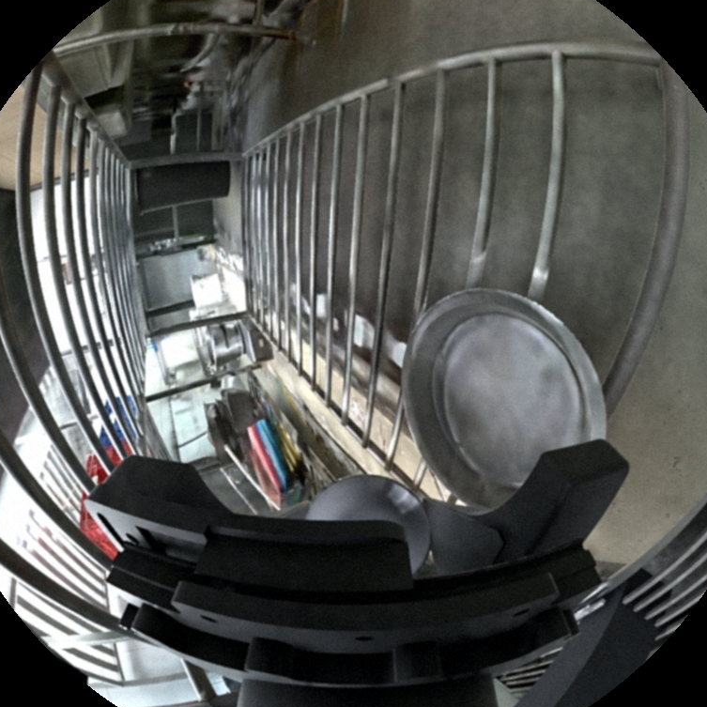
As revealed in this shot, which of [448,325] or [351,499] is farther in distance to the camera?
[448,325]

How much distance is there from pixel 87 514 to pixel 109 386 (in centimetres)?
67.4

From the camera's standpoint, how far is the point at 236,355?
1429mm

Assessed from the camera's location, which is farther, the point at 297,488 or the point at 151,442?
the point at 151,442

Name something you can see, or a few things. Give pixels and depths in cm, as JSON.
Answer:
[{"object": "blue cutting board", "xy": [265, 442], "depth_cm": 100.1}, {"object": "shiny metal containers", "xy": [223, 350], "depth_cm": 135.0}]

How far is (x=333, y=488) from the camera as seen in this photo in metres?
0.141

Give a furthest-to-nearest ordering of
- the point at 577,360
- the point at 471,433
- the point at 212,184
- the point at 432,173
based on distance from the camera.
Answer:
the point at 212,184 → the point at 471,433 → the point at 432,173 → the point at 577,360

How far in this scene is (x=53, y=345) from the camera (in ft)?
0.647

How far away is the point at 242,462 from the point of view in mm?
1236

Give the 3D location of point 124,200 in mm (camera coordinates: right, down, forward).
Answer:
(-723, -481, 639)

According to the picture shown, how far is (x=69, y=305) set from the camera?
0.248 meters

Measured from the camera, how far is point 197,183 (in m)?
1.382

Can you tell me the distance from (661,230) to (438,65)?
304 mm

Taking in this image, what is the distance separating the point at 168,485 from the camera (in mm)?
42

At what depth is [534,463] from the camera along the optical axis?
0.877ft

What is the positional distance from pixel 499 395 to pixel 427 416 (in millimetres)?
117

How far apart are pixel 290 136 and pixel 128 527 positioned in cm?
78.4

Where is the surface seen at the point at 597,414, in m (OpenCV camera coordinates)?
(0.196, 0.050, 0.176)
